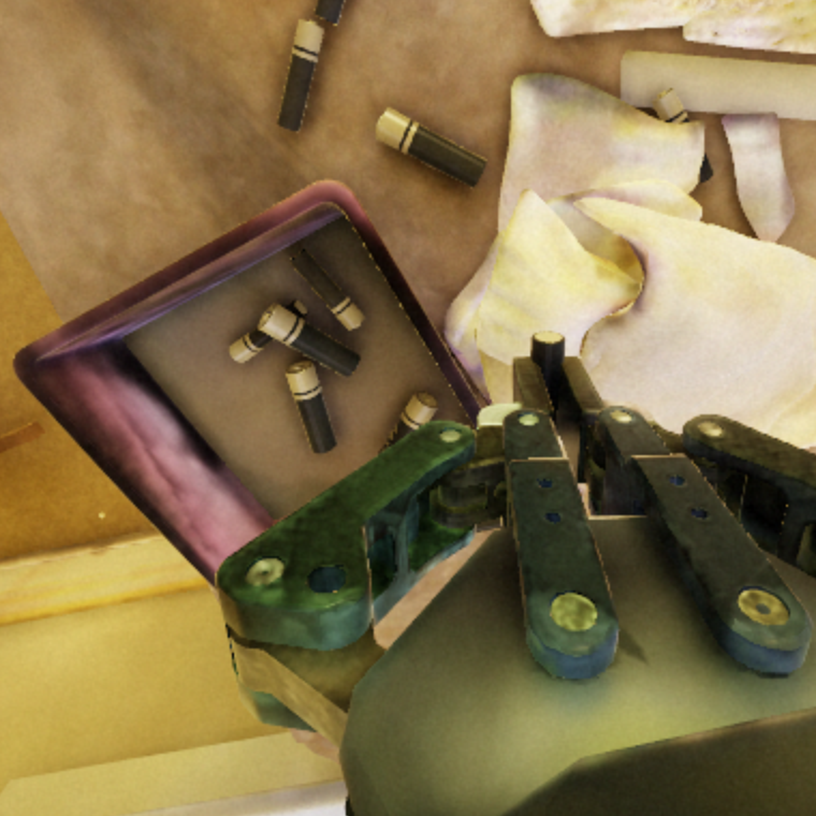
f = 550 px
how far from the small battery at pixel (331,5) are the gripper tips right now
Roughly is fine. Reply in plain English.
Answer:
Straight-line range from the fingertips to the small battery at pixel (331,5): 18 centimeters.
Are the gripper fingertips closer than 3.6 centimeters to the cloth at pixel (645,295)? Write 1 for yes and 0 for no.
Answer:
0
